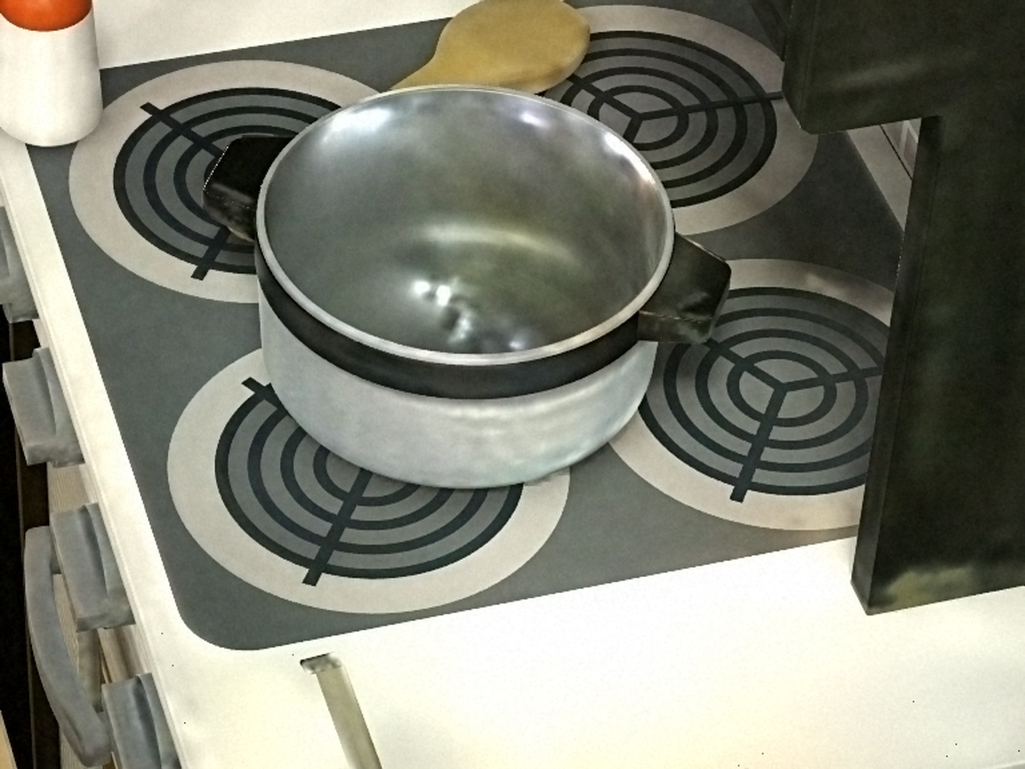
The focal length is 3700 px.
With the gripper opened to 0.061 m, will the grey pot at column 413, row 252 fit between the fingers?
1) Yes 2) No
2
